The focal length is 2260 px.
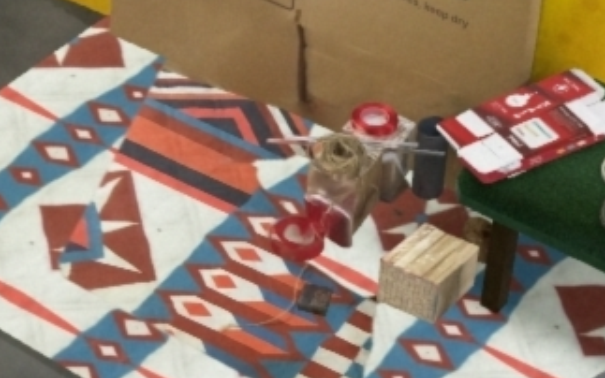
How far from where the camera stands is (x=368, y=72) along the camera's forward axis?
12.637ft

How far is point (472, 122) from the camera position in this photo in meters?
3.530

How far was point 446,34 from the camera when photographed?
3701 mm

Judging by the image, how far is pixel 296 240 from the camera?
3741mm

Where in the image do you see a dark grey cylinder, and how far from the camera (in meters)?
(422,171), 3.792 meters

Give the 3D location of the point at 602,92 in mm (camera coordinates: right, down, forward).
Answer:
(477, -153, 3607)

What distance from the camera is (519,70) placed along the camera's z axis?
3651 mm

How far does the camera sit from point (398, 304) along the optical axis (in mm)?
3612

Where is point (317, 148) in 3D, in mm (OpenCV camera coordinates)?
(25, -66, 3702)

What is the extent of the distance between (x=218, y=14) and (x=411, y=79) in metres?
0.404

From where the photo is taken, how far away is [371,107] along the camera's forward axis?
12.546ft

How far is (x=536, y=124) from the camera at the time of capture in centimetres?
353.0
